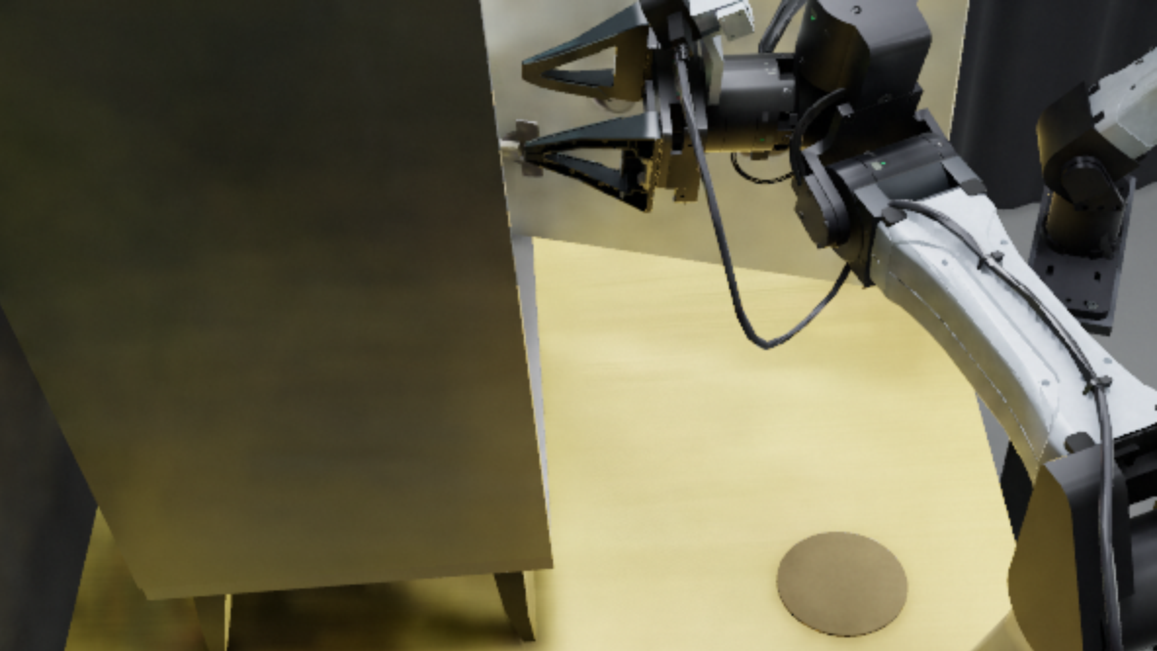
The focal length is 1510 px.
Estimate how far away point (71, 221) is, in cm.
88.3
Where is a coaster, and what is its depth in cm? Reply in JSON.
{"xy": [860, 593], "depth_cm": 121.4}
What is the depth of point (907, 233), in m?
0.810
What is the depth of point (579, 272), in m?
1.514
